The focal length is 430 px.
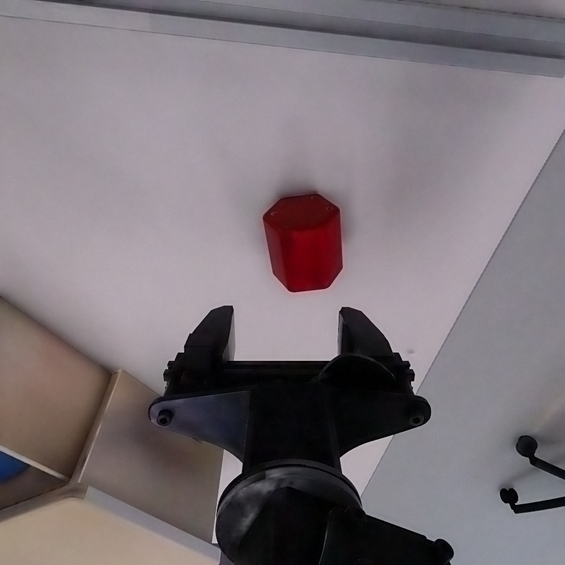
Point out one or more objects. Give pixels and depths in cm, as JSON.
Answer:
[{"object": "red hexagonal block", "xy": [303, 235], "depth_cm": 22.0}]

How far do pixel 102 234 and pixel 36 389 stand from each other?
0.392ft

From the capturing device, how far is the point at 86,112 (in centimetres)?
21.8

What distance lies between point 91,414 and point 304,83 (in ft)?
0.89

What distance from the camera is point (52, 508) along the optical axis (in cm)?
27.5

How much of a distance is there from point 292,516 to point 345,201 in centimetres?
18.6

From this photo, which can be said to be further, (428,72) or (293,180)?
(293,180)

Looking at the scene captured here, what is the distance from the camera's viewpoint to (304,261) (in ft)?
0.76

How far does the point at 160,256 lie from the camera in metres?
0.28

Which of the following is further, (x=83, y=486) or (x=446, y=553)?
(x=83, y=486)

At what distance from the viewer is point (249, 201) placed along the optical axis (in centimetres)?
25.1

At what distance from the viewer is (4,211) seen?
255 millimetres

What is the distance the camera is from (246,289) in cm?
29.4

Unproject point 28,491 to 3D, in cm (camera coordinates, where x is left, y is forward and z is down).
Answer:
(18.3, 30.8, 15.0)

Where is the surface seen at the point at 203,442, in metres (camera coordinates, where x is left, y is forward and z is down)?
(0.072, 0.390, 0.146)

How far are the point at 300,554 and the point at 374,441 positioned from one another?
13.88 inches

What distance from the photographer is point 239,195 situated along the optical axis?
248 mm

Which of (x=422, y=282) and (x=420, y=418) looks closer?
(x=420, y=418)
